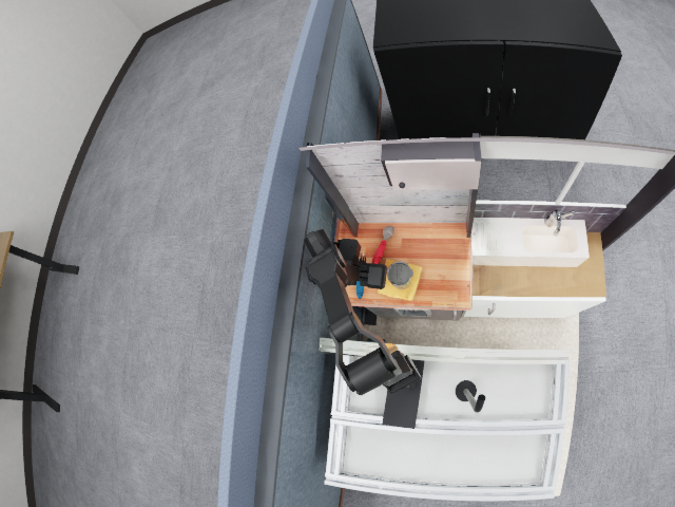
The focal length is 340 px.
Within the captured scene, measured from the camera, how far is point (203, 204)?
2.004 m

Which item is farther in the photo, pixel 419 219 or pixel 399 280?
pixel 419 219

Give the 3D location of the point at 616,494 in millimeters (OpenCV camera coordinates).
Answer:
(1230, 1063, 871)

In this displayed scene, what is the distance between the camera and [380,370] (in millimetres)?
505

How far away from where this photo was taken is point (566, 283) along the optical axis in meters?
0.869

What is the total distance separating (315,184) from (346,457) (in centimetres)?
80.2

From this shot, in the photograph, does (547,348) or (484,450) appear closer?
(484,450)

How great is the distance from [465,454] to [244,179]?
1788 mm

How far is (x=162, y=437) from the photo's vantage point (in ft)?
5.303

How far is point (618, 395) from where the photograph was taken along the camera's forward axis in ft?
3.365

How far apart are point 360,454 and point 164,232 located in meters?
1.834

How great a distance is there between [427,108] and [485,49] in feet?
1.256

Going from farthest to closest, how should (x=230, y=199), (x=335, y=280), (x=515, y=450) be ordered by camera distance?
1. (x=230, y=199)
2. (x=515, y=450)
3. (x=335, y=280)

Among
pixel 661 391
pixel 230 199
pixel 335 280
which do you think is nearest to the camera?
pixel 335 280

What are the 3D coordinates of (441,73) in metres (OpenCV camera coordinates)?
(0.372, -0.644, 1.069)

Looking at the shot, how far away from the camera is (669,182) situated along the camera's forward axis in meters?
0.475

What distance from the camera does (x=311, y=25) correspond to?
0.992 metres

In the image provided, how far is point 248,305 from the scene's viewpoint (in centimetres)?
72.9

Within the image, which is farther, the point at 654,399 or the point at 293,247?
the point at 654,399

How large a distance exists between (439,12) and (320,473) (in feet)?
5.552

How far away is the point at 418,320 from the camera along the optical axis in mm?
1412

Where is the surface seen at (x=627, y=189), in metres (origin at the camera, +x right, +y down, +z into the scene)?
(1.439, -0.317, 1.249)

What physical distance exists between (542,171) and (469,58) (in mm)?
756
